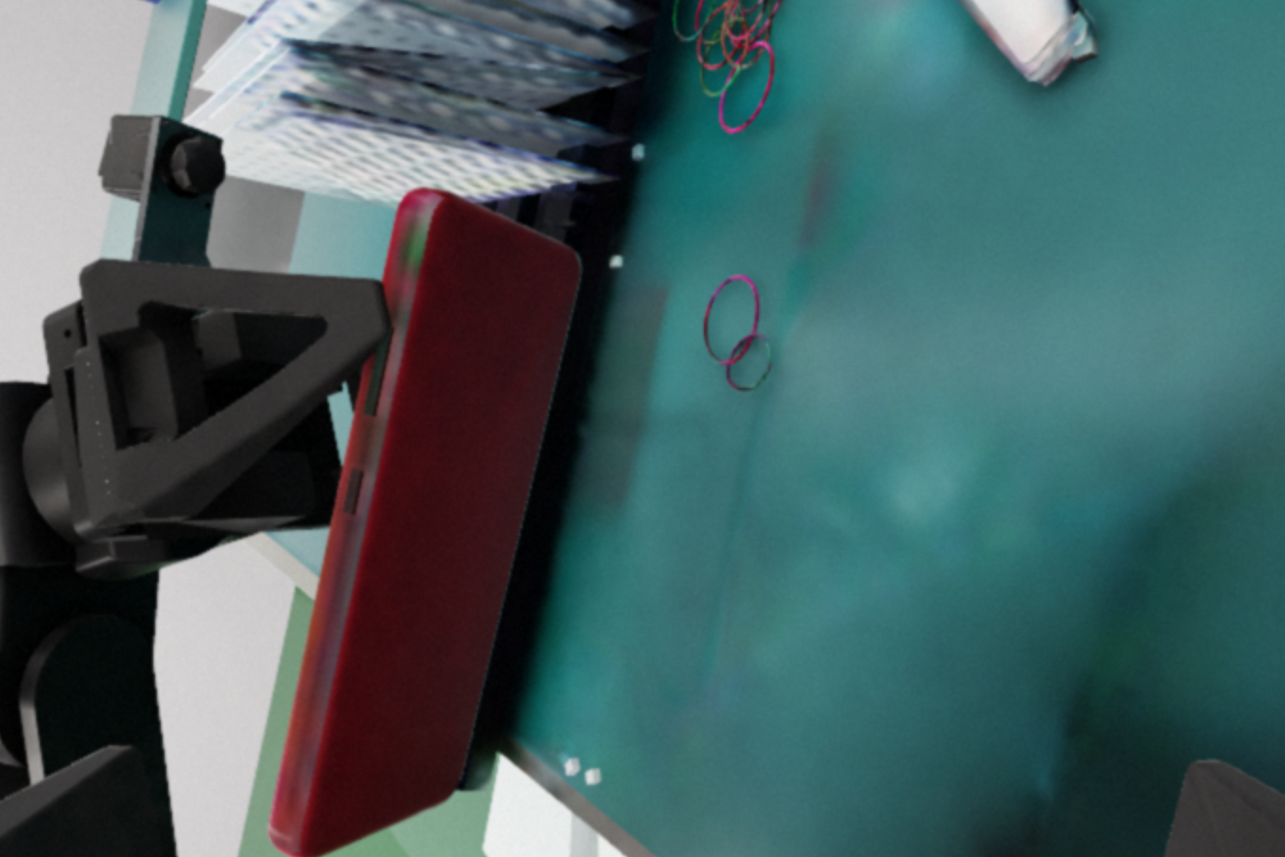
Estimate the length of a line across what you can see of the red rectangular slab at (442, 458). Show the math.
True size ≈ 16.9 cm
Opposite edges: (363, 837), (495, 212)
Size in the image = √((495 − 363)² + (837 − 212)²) = 639 px
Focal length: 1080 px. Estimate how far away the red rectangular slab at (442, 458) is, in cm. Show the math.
Distance = focal length × true size ÷ size in the image = 1080 × 16.9 ÷ 639 = 28.6 cm
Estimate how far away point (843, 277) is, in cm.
33.2
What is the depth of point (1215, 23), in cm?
24.1
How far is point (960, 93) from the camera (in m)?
0.304
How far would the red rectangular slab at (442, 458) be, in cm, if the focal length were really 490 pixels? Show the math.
Distance = focal length × true size ÷ size in the image = 490 × 16.9 ÷ 639 = 13.0 cm
